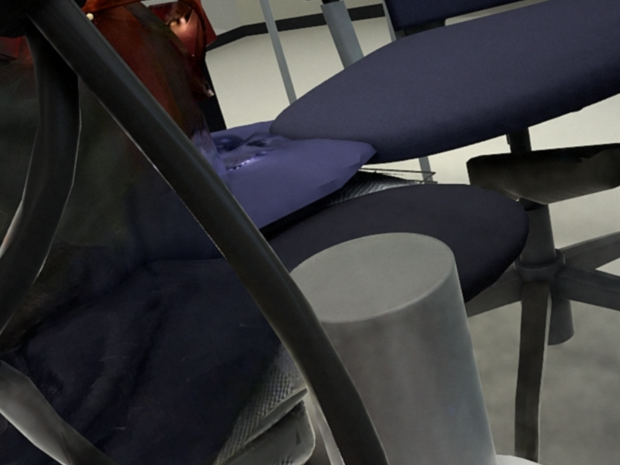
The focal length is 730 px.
Quick one: depth of the spot at 226,430? Give it in centimeters.
=> approx. 42.1 cm
Camera-to-spot at 510,290 range? Give it in centimeters.
=> approx. 108.2 cm
How far do you reckon the spot at 608,251 is from the spot at 226,430? Give it in centimeters.
=> approx. 88.4 cm
Would the spot at 608,251 be farther from the viewpoint than the spot at 513,237? (Y/N)
=> Y
Depth estimate for the spot at 25,438, please. Give it in centimeters.
=> approx. 40.4 cm
From the camera, how far is the spot at 301,153? Give it in centimeters.
=> approx. 69.4 cm
How far away does the spot at 338,341 sit from the point where this was shot? Give it in centimeters.
=> approx. 16.0 cm
Can you measure the spot at 25,438 to the spot at 510,290? Give it in centimeters.
=> approx. 81.5 cm
